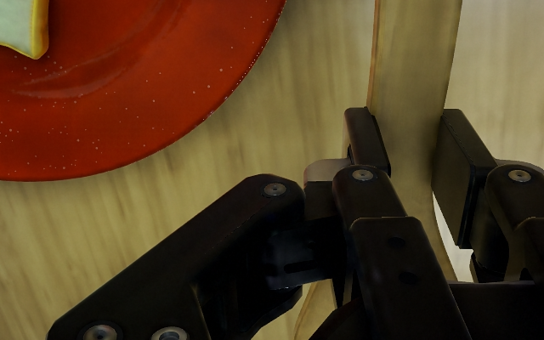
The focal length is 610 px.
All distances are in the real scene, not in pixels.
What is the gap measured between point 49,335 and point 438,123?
111 millimetres

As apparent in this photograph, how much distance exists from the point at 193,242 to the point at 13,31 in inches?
7.46

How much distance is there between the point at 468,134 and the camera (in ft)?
0.489

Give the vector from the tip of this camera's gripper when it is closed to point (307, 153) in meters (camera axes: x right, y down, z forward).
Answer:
(-0.018, 0.001, 0.135)

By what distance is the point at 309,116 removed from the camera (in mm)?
295

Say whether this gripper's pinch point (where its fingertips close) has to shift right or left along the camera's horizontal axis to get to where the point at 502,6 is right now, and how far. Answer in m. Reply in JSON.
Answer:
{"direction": "right", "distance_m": 0.065}

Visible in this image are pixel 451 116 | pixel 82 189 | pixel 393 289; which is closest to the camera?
pixel 393 289

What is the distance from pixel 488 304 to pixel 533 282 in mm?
12

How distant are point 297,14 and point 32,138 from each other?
5.28 inches

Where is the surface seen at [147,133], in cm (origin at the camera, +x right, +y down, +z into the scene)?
(-5.6, -1.6, 27.7)

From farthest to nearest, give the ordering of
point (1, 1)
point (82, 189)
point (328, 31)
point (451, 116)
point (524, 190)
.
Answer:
point (82, 189) > point (328, 31) > point (1, 1) > point (451, 116) > point (524, 190)

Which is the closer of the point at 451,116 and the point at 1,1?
the point at 451,116

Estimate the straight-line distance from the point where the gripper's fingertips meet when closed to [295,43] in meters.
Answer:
0.120

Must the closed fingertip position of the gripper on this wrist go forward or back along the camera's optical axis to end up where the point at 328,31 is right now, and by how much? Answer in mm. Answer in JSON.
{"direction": "forward", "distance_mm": 103}

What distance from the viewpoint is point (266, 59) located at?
0.923 ft

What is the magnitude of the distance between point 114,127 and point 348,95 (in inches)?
4.32

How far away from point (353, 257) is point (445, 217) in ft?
0.193

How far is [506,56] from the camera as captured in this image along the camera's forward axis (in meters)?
0.278

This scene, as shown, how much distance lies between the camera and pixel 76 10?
0.881 ft

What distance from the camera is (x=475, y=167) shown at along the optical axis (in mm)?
135

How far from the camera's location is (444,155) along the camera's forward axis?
15.5cm

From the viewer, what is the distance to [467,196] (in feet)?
0.452

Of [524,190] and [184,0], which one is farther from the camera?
[184,0]

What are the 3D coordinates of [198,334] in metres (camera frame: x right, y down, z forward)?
(-0.010, 0.023, 0.087)

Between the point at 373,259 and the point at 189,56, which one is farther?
the point at 189,56

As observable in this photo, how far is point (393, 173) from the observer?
0.552 feet

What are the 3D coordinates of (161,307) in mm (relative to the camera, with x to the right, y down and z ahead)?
(-16, 20, 91)
